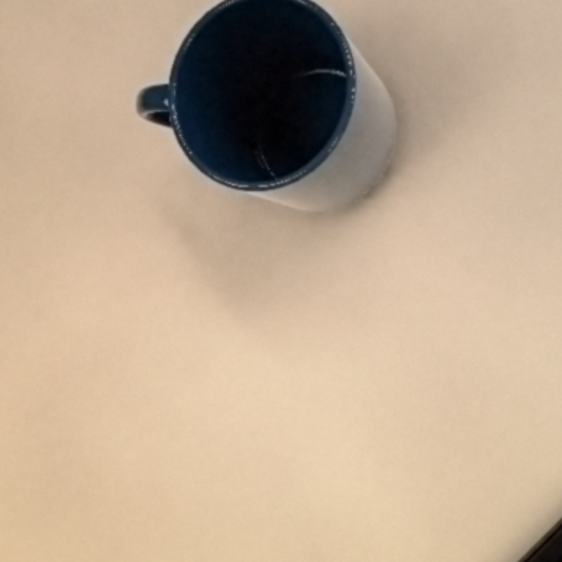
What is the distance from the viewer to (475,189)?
0.364 meters

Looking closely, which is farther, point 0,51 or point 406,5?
point 0,51

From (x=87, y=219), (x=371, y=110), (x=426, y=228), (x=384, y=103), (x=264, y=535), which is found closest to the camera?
(x=371, y=110)

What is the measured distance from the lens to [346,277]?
385 millimetres

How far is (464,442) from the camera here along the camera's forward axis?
0.365 metres

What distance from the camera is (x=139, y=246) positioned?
42.4 cm

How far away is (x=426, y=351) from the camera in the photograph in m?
0.371

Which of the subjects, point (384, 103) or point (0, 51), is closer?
point (384, 103)

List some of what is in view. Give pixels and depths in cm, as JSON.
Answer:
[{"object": "mug", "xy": [251, 106], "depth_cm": 38.6}]

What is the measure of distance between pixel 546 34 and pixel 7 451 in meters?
0.379

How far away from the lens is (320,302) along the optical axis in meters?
0.389

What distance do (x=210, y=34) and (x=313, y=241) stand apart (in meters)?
0.121

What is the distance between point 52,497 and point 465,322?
26.4cm

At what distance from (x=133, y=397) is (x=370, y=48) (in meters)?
0.230

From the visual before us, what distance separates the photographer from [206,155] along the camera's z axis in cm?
32.2

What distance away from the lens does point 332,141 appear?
0.948ft

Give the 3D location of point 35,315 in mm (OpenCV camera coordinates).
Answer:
(-146, 20, 447)

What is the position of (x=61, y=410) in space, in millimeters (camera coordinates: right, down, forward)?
(-129, 77, 441)
